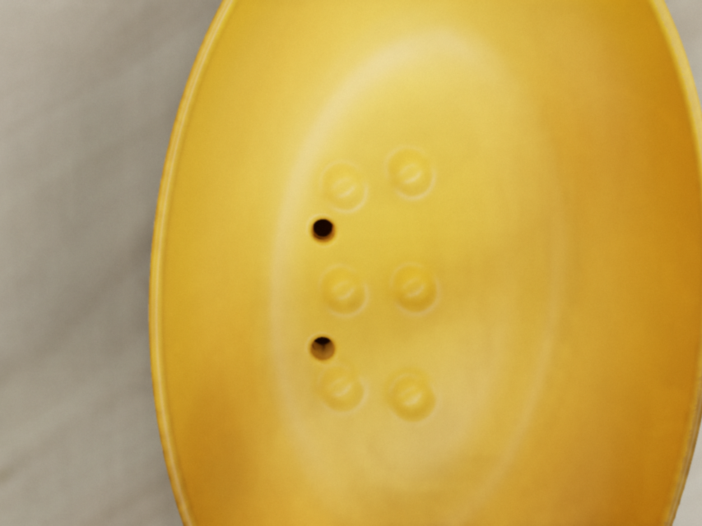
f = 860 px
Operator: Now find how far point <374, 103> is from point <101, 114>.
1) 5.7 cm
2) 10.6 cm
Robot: 1
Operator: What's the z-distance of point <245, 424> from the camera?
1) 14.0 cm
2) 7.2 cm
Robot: 1
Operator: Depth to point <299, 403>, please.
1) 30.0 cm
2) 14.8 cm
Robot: 2
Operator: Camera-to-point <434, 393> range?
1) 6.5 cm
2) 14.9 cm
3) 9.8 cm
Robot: 2
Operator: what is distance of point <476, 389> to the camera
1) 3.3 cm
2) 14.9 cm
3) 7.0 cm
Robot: 2
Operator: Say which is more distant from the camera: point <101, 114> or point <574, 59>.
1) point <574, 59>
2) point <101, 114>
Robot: 2
